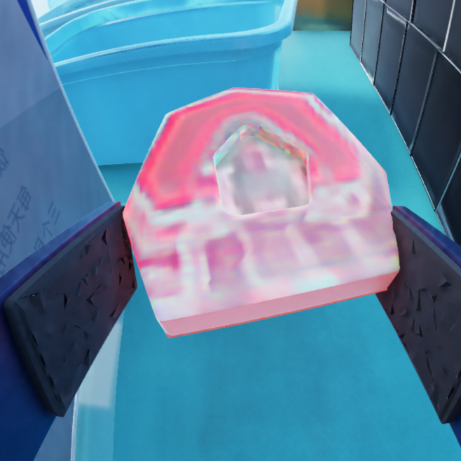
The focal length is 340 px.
### offset fingertips→the black box at (370, 36), gripper frame, all three axes
Report lengths in mm. Answer in JSON. Use signs: + is right and up and forward.
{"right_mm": 121, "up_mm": 129, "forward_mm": 298}

